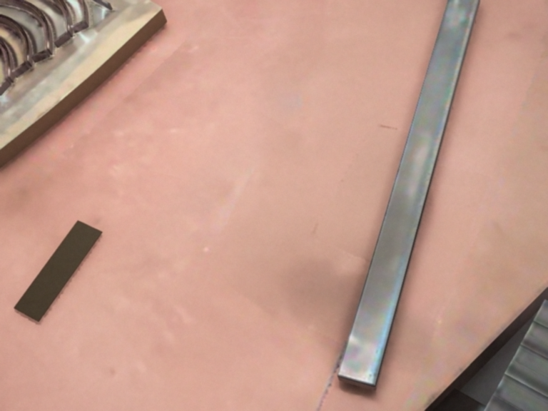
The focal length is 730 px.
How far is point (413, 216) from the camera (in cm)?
39.4
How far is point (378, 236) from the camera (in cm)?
39.2
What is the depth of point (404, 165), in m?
0.411
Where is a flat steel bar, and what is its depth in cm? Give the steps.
Pixel: (409, 200)
Opposite edges: (393, 186), (428, 195)
Apparent size = √((428 − 393)² + (195 − 186)²) = 36 px
Physical size ≈ 2.0 cm
Distance = focal length × physical size / apparent size = 730 × 2.0 / 36 = 40.6 cm
